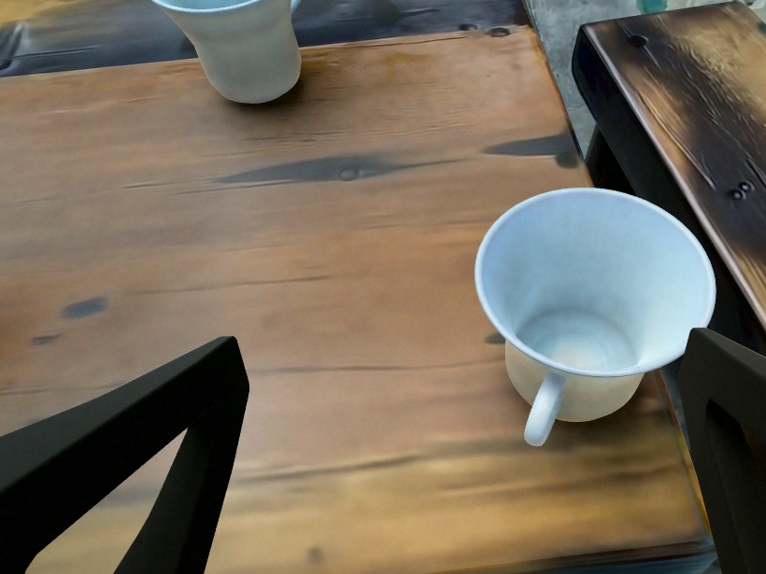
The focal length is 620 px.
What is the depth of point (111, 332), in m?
0.308
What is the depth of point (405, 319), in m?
0.309
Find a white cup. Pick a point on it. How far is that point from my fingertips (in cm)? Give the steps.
Where the fingertips would meet: at (460, 358), depth ≈ 12.3 cm
White cup: at (635, 311), depth ≈ 26.8 cm
Forward = object depth - fingertip depth = 26.8 - 12.3 = 14.5 cm
Right of the fingertips ≈ 7.3 cm
Down from the fingertips ≈ -1.2 cm
Distance = √(forward² + right² + down²) = √(14.5² + 7.3² + (-1.2)²) = 16.3 cm
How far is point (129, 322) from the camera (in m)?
0.311
